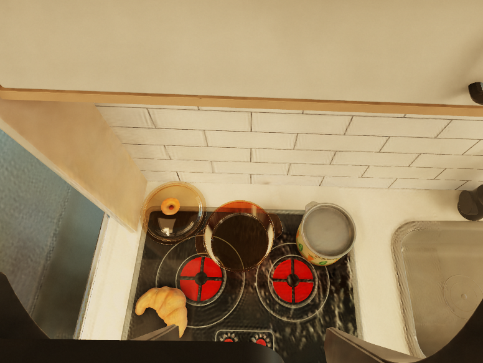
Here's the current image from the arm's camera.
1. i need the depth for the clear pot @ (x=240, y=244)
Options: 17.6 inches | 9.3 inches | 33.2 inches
17.6 inches
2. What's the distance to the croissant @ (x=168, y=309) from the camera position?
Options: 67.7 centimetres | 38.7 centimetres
38.7 centimetres
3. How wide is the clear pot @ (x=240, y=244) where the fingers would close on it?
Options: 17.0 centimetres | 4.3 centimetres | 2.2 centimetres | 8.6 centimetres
8.6 centimetres
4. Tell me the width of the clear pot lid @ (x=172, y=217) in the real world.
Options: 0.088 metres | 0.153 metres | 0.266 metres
0.088 metres
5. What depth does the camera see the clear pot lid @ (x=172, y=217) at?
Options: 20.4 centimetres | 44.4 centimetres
44.4 centimetres
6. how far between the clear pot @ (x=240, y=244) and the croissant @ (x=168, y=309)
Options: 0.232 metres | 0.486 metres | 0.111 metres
0.111 metres
